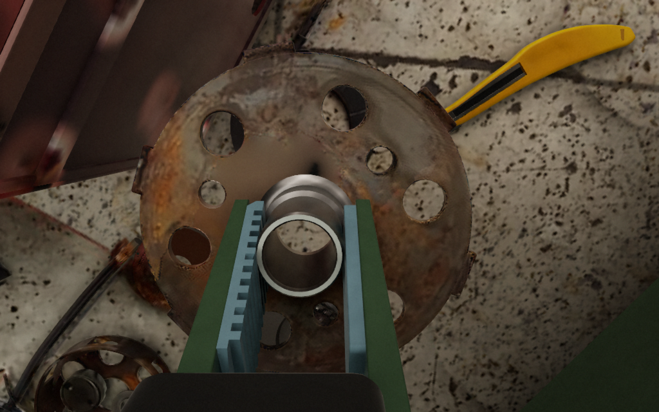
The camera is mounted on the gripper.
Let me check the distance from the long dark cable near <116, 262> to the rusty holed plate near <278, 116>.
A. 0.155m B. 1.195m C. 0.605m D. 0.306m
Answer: D.
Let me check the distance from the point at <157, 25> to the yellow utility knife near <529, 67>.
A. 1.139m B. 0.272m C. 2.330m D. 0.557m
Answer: B.
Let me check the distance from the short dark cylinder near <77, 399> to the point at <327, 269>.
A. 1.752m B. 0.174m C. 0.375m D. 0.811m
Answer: C.
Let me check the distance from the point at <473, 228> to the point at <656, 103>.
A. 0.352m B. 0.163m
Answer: B.
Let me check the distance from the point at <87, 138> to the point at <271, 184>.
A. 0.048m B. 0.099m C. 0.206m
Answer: B.
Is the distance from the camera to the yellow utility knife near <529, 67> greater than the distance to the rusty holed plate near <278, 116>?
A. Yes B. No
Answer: A.
